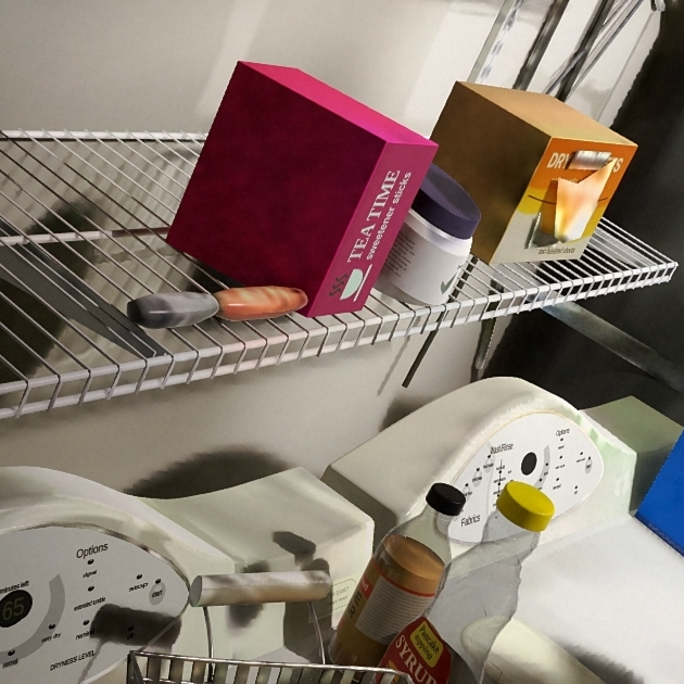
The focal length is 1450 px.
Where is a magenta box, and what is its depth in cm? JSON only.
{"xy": [266, 186], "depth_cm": 105.3}
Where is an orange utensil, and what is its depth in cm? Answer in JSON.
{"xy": [236, 298], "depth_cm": 99.9}
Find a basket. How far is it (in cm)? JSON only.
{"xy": [270, 592], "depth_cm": 105.8}
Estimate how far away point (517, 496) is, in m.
1.114
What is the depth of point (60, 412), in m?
1.468
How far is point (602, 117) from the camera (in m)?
2.151
